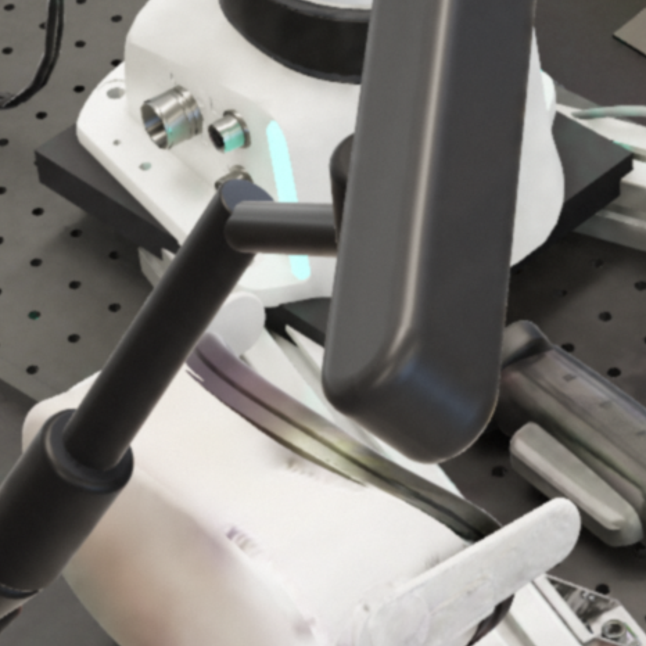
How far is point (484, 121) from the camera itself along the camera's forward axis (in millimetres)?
774

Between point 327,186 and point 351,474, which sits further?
point 327,186

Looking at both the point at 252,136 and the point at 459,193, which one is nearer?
the point at 459,193

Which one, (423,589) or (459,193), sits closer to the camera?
(459,193)

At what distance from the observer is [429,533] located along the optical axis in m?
1.147

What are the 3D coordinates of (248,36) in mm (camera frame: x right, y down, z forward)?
(-30, -116, 1326)

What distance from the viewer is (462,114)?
769 mm

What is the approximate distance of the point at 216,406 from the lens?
1.185 m

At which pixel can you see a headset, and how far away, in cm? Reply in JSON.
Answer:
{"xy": [312, 559], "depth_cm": 112.8}

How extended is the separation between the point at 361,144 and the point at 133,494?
1.342 ft

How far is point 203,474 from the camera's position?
1153 mm

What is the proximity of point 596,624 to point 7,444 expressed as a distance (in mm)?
283

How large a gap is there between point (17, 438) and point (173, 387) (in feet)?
0.749

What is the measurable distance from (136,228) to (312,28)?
0.171 meters

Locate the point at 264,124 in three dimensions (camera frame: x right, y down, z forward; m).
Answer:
(-0.024, -0.081, 1.334)

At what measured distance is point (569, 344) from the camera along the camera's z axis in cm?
142.0

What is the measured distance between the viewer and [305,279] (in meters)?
1.364

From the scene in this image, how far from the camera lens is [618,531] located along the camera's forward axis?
128.8cm
